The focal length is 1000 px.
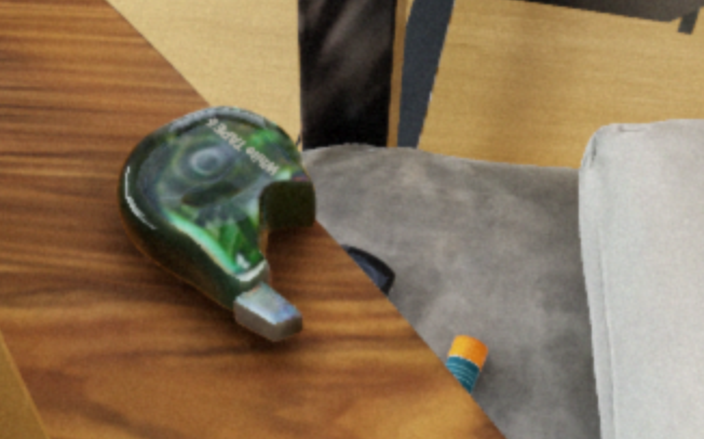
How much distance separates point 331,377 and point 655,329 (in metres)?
0.426

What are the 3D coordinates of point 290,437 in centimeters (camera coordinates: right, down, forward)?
(-1.5, 5.2, 23.9)

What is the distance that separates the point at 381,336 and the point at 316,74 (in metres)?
0.764

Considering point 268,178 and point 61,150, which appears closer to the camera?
point 268,178

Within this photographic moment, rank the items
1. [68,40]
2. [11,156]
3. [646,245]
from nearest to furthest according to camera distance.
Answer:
[11,156] → [68,40] → [646,245]

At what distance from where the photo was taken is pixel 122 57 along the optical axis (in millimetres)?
327

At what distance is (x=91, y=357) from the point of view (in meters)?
0.253

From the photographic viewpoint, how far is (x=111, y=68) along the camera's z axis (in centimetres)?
32.3

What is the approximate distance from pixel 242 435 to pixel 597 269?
0.524m

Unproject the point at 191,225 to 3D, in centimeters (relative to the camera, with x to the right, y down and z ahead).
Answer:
(-4.1, 0.2, 25.3)

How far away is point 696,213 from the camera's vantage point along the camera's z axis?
2.169 feet

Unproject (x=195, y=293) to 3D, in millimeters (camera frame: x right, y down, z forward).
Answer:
(-42, 20, 266)

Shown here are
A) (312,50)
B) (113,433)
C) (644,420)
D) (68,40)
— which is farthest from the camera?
(312,50)

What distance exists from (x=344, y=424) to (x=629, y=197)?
0.509 metres

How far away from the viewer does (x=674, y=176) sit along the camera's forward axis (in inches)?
27.18

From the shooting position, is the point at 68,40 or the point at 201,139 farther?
the point at 68,40

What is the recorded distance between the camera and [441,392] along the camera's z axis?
24.7cm

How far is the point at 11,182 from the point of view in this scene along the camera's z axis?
0.956 ft

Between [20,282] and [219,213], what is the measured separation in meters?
0.060

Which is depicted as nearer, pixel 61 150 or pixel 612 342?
pixel 61 150

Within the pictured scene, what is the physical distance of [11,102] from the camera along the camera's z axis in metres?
0.313

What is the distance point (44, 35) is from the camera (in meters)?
0.334
